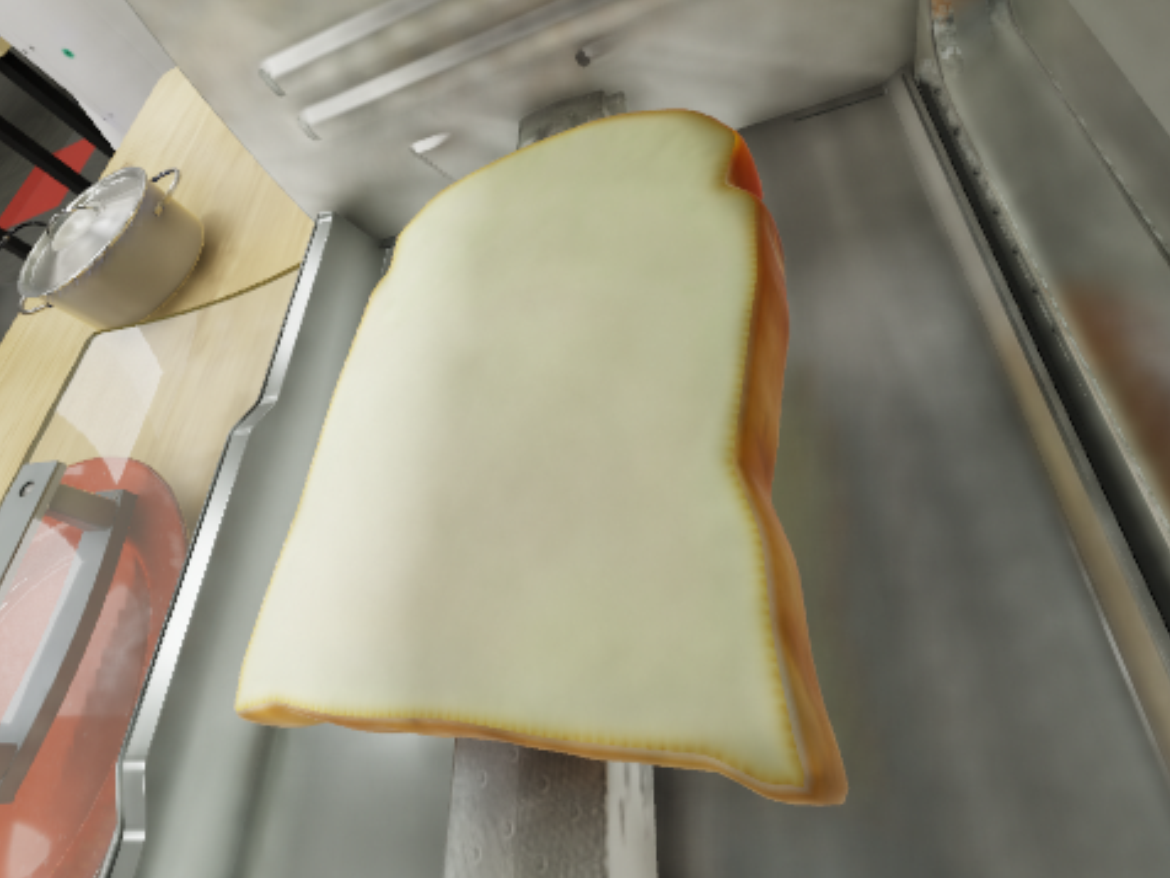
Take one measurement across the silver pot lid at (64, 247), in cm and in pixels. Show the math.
True span ≈ 12.3 cm
Edges: (17, 288), (147, 176)
Apparent span = √((147 - 17)² + (288 - 176)²) = 172 px
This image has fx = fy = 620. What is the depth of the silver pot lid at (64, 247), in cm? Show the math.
Depth = focal length · true span / apparent span = 620 · 12.3 / 172 = 44.3 cm
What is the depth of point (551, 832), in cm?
9.5
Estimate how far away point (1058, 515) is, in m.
0.12
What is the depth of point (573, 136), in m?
0.15
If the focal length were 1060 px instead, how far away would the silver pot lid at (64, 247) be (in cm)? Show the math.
Depth = focal length · true span / apparent span = 1060 · 12.3 / 172 = 75.8 cm
